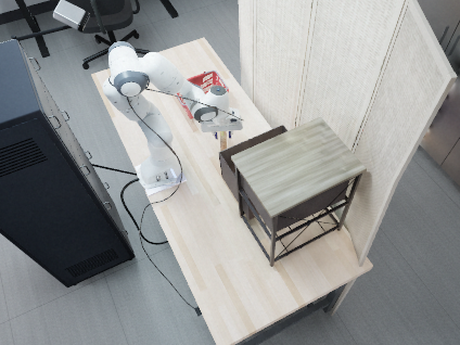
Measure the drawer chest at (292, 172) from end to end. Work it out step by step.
Actual size ≈ 55.8 cm
Edge pixels: (270, 130), (326, 235)
Size in pixels = √((326 - 270)² + (235 - 130)²) = 119 px
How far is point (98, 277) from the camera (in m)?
2.528
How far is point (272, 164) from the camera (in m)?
1.441
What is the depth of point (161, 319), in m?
2.385
